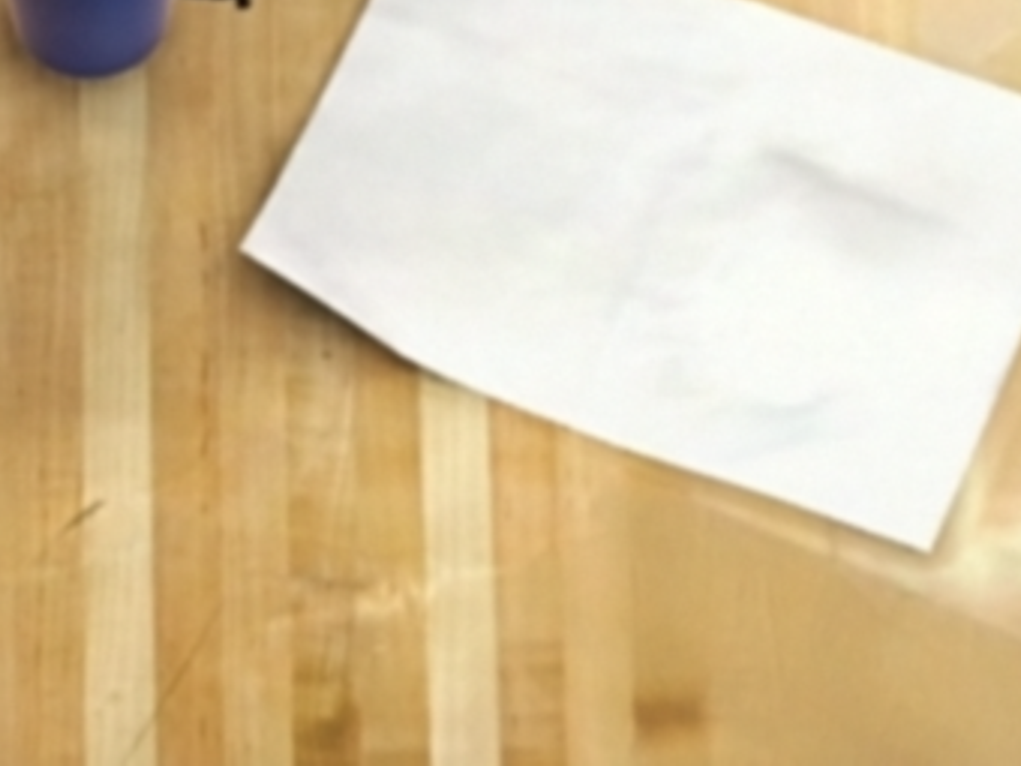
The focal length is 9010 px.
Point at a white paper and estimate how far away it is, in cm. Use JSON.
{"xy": [530, 211], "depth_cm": 354.7}
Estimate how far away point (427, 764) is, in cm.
341.0
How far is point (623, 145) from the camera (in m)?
3.567
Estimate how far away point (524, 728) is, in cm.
342.0
